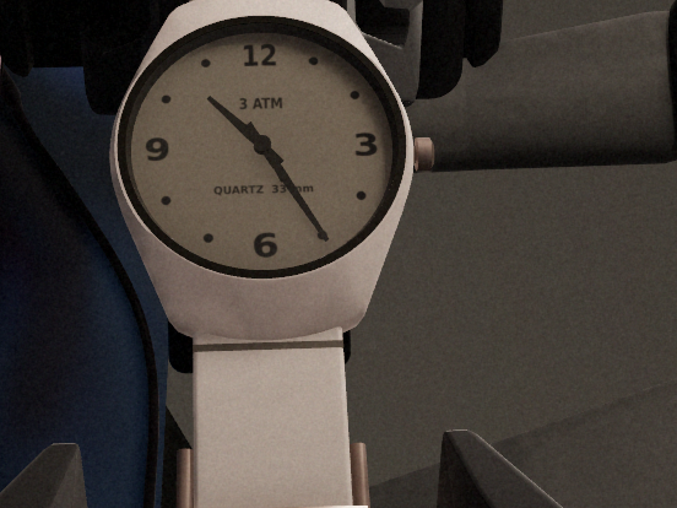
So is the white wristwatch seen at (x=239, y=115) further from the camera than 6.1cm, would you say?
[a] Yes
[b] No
[a] Yes
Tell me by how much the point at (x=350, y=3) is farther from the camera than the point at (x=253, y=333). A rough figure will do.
2cm
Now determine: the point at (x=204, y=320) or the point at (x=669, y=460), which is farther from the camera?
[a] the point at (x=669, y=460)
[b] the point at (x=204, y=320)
[a] the point at (x=669, y=460)
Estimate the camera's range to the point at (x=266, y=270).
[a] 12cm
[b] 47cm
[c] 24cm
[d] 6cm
[a] 12cm
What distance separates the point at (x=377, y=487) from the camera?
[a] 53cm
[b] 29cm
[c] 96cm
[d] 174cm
[a] 53cm
